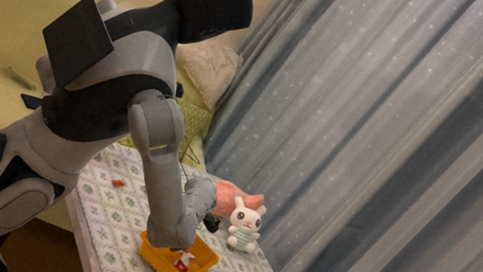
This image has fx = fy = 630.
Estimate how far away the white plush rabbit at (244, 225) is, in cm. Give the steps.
True span ≈ 16.2 cm
Opposite edges: (239, 250), (249, 208)
Span in the image = √((249 - 239)² + (250 - 208)²) = 43 px
Distance = focal length × true span / span in the image = 630 × 16.2 / 43 = 237.3 cm
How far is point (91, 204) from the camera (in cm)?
202.9
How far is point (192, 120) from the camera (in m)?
3.368
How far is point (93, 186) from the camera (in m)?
2.124
